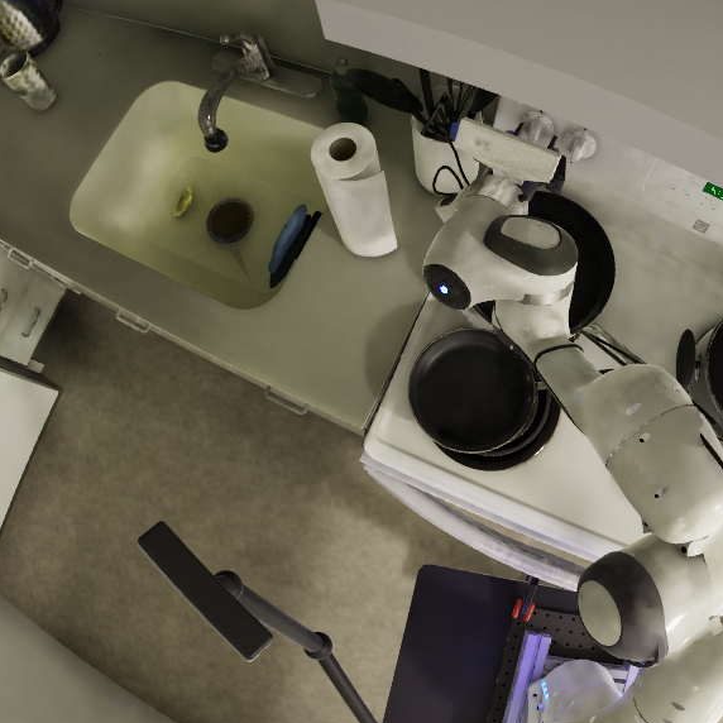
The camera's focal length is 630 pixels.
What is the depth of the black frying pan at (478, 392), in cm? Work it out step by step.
Real span ~ 20.3 cm
Opposite edges: (425, 347), (514, 435)
Span in the image = sqrt((514 - 425)**2 + (435 - 347)**2) = 125 px
Depth = focal length * real span / span in the image = 630 * 20.3 / 125 = 102.3 cm
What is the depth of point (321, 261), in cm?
111.8
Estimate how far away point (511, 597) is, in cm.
110.5
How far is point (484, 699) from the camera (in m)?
1.049
